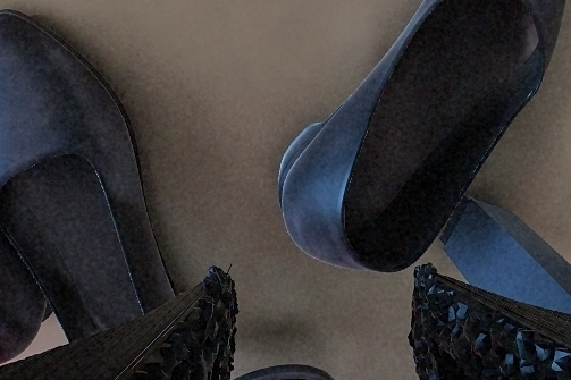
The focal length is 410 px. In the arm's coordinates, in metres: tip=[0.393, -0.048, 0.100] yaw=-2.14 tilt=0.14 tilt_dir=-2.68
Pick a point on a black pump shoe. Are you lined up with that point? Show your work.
Black pump shoe: at (26, 143)
Going straight down, the gripper lands at: (269, 119)
Gap right in the image ≈ -0.127 m
Gap up in the image ≈ 0.006 m, after correcting for the viewing angle (in raw pixels, the point is below the landing spot)
Image right, in the arm's axes = (cos(yaw), sin(yaw)) = (cos(-2.14), sin(-2.14)) = (-0.539, -0.842)
Image up, in the arm's axes = (-sin(yaw), cos(yaw)) = (0.842, -0.539)
Move = gap right × image right + gap up × image up = -0.127 × (-0.539, -0.842) + 0.006 × (0.842, -0.539) = (0.074, 0.104) m
New position = tip + move = (0.393, -0.048) + (0.074, 0.104) = (0.467, 0.056) m
Distance to move = √(0.074² + 0.104²) = 0.128 m
Lined up (within 0.02 m)? 0.128 ≥ 0.02, so no
